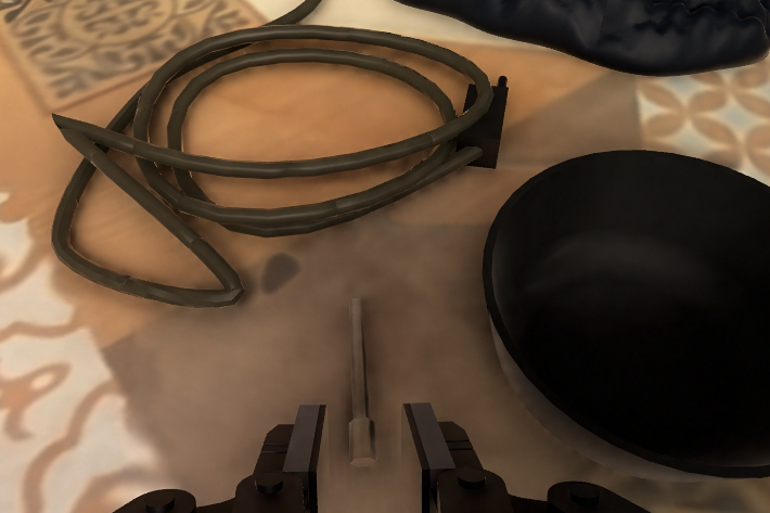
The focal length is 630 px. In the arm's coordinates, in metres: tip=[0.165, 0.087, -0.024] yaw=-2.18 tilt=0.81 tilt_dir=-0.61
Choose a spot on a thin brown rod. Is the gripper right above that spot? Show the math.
Thin brown rod: pixel (363, 456)
Where the gripper would land: (364, 491)
Error right in the image ~ 0.000 m
Error up in the image ~ 0.009 m
Image right, in the arm's axes = (cos(yaw), sin(yaw)) = (cos(-2.18), sin(-2.18)) = (-0.572, -0.820)
Image up, in the arm's axes = (-sin(yaw), cos(yaw)) = (0.820, -0.572)
Move = error right * image right + error up * image up = 0.000 * (-0.572, -0.820) + 0.009 * (0.820, -0.572) = (0.007, -0.005) m
Goal = tip + move = (0.165, 0.087) + (0.007, -0.005) = (0.172, 0.082) m
Length of the move = sqrt(0.007**2 + (-0.005)**2) = 0.009 m
Lined up (within 0.02 m)? 0.009 < 0.02, so yes
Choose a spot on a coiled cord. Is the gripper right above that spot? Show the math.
Coiled cord: pixel (482, 146)
Where the gripper would land: (364, 491)
Error right in the image ~ 0.048 m
Error up in the image ~ 0.127 m
Image right, in the arm's axes = (cos(yaw), sin(yaw)) = (cos(-2.18), sin(-2.18)) = (-0.572, -0.820)
Image up, in the arm's axes = (-sin(yaw), cos(yaw)) = (0.820, -0.572)
Move = error right * image right + error up * image up = 0.048 * (-0.572, -0.820) + 0.127 * (0.820, -0.572) = (0.077, -0.112) m
Goal = tip + move = (0.165, 0.087) + (0.077, -0.112) = (0.242, -0.025) m
Length of the move = sqrt(0.077**2 + (-0.112)**2) = 0.136 m
Lined up (within 0.02 m)? 0.136 >= 0.02, so no
